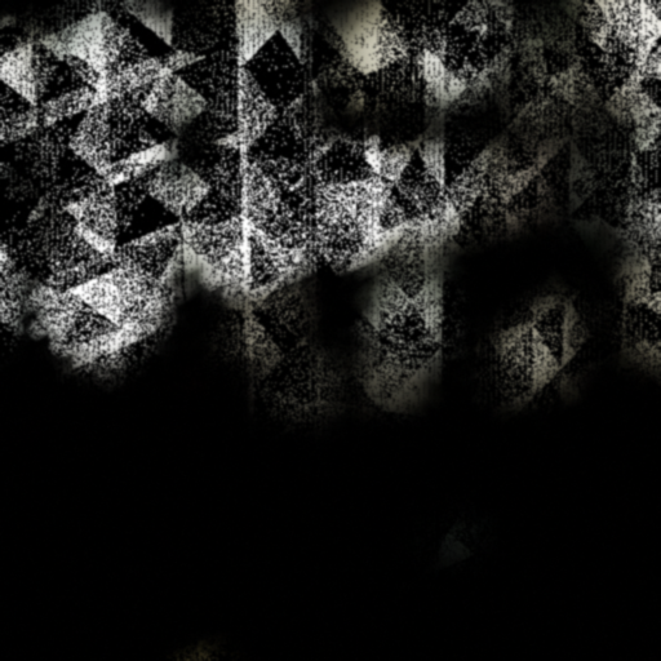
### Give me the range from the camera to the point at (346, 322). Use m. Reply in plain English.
The depth is 2.05 m.

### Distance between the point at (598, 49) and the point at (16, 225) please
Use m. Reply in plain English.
0.56 m

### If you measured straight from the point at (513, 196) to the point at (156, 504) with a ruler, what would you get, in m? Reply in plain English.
The distance is about 0.46 m.

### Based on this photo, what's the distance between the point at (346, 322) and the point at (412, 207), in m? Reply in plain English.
Roughly 0.13 m.

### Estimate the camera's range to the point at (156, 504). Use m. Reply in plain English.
The camera is 2.08 m from the point at (156, 504).

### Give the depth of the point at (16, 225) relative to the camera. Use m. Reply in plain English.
I'd say 1.92 m.

